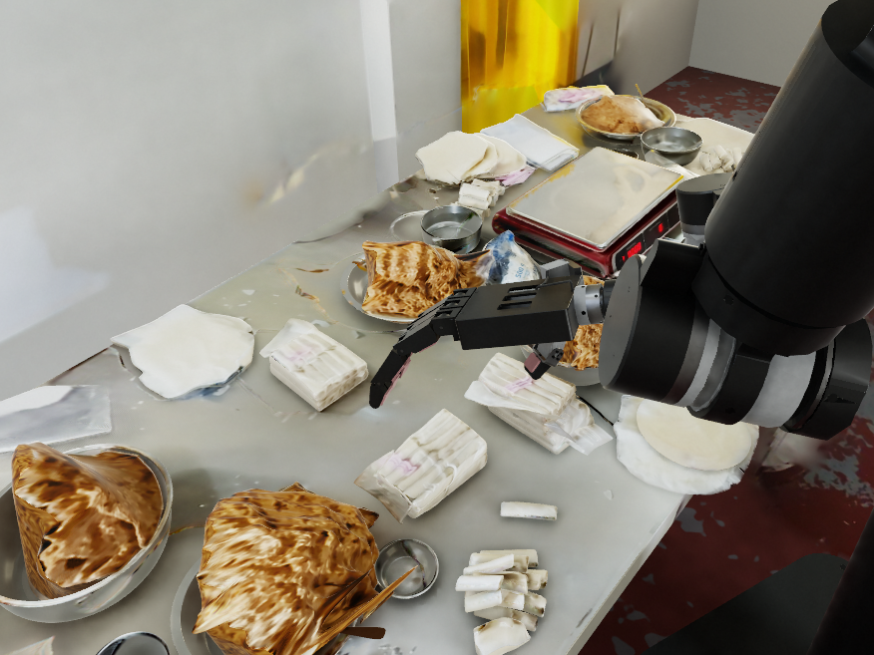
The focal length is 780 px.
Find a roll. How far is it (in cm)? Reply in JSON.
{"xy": [518, 512], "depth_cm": 107.5}
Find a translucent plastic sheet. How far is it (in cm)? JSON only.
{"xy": [37, 421], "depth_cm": 125.4}
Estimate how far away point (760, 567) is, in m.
1.940
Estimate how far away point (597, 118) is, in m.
2.039
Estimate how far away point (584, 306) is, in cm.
86.3
